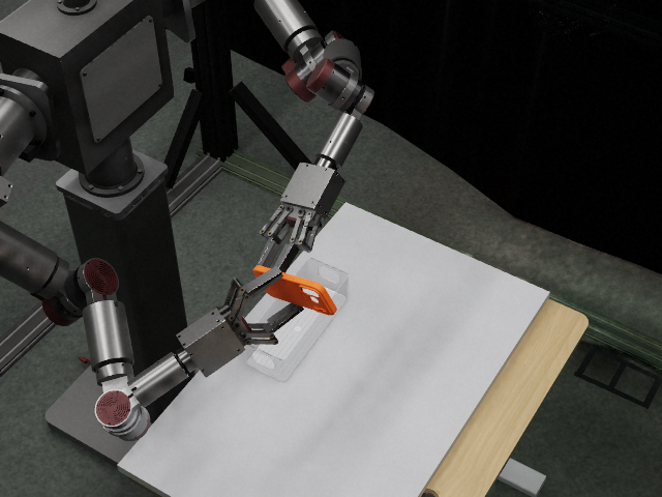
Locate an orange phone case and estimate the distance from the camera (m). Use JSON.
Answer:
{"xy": [292, 294], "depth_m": 1.889}

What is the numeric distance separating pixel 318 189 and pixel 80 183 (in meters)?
0.63

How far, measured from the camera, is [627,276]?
10.695ft

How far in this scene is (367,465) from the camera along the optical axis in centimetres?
207.8

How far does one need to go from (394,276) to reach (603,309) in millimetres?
1015

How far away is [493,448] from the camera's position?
2126mm

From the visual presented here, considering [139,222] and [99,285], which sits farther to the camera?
[139,222]

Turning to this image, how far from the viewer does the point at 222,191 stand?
11.499 feet

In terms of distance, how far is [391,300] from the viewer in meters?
2.35

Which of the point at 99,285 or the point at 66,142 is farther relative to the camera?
the point at 66,142

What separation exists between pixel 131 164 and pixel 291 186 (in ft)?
1.56

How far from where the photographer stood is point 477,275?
7.845 feet

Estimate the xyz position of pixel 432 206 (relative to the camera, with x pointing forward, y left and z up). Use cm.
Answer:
(345.6, -31.0, 12.7)

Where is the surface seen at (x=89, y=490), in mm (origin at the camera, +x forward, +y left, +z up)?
(2791, 593, -593)

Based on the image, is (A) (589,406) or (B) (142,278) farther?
(A) (589,406)

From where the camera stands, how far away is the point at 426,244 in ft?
8.04

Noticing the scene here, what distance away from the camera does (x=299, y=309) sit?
191.3cm

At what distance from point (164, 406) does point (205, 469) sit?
0.76 m
